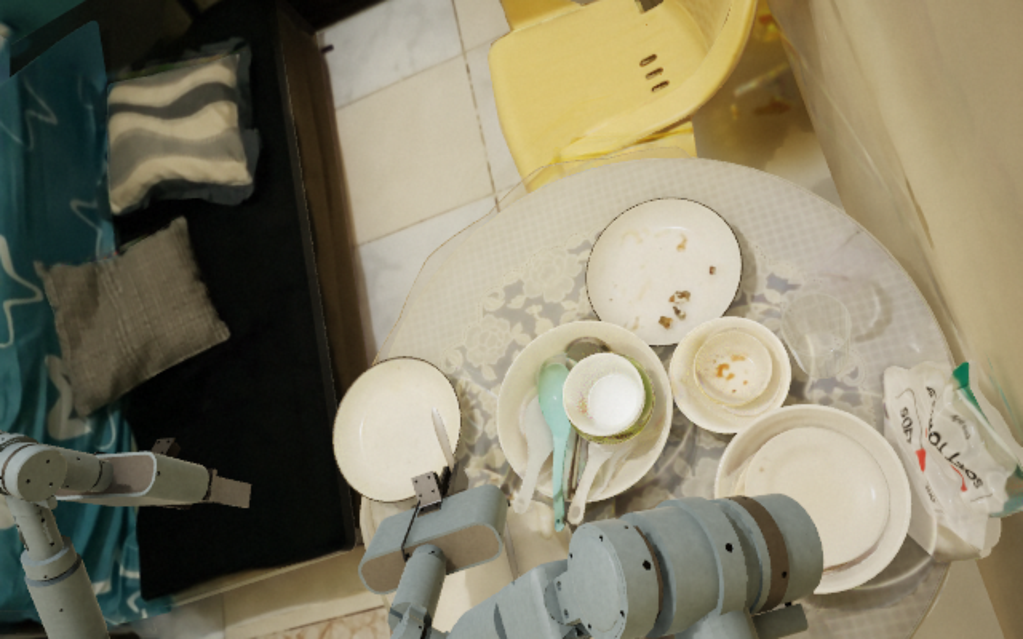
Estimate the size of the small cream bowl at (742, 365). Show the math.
True size ≈ 9.2 cm
Edge pixels: (693, 368), (772, 368)
Apparent size = 772 - 693 = 79 px
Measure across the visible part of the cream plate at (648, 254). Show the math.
True size ≈ 20.1 cm
Edge pixels: (599, 235), (732, 303)
Apparent size = √((732 - 599)² + (303 - 235)²) = 149 px
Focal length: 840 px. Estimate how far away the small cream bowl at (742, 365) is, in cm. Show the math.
Depth = focal length × true size / apparent size = 840 × 9.2 / 79 = 97.8 cm
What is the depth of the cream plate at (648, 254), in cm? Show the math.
Depth = focal length × true size / apparent size = 840 × 20.1 / 149 = 113.3 cm
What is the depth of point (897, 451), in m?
0.936
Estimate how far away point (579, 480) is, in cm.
107.1
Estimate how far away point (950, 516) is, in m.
0.854
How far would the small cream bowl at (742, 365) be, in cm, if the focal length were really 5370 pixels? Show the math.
Depth = focal length × true size / apparent size = 5370 × 9.2 / 79 = 625.4 cm
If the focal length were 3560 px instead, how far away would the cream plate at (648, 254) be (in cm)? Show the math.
Depth = focal length × true size / apparent size = 3560 × 20.1 / 149 = 480.2 cm
